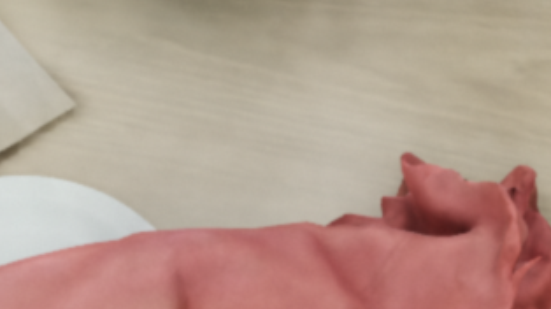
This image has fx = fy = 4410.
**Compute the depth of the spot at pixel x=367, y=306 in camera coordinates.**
Roughly 8.0 ft.

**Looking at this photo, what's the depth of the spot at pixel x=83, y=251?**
The camera is 8.0 ft from the spot at pixel x=83, y=251.

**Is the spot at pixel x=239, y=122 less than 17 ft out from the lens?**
Yes.

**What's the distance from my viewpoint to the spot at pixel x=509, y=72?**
Somewhere near 8.5 ft.

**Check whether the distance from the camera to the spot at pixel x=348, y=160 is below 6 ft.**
No.

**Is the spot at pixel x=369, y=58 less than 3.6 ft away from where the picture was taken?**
No.

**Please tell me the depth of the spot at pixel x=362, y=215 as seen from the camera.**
Approximately 8.3 ft.

